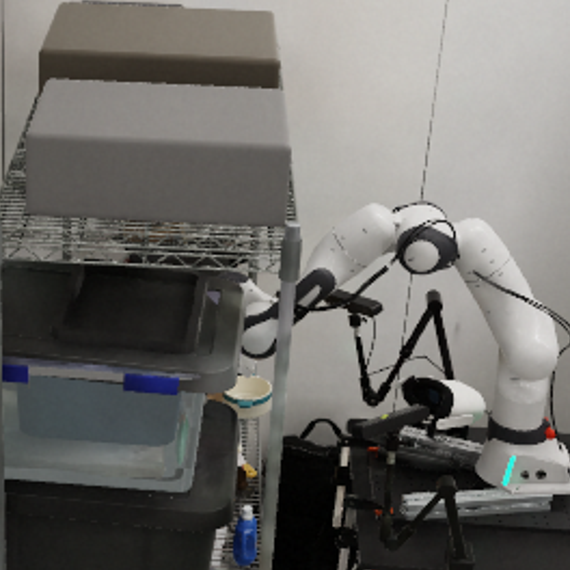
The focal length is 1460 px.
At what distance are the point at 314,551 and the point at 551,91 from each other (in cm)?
143.4

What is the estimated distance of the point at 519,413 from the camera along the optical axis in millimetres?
3179

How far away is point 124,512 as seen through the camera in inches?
106.15

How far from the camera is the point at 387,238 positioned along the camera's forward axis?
10.021ft

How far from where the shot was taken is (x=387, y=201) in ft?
13.04

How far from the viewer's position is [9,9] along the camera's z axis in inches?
144.60

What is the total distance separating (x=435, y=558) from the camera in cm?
307.0

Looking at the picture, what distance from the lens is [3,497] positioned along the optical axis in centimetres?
265.9

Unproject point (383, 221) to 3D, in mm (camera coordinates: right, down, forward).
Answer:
(201, -131, 3043)

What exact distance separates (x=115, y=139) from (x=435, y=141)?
163.0 cm

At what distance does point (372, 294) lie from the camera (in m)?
4.09

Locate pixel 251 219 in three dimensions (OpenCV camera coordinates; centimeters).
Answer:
(-5.8, -11.2, 250.2)

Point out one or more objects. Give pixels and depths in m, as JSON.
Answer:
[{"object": "clear storage bin", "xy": [89, 443], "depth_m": 2.676}, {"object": "grey bin", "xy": [221, 163], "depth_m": 2.457}]
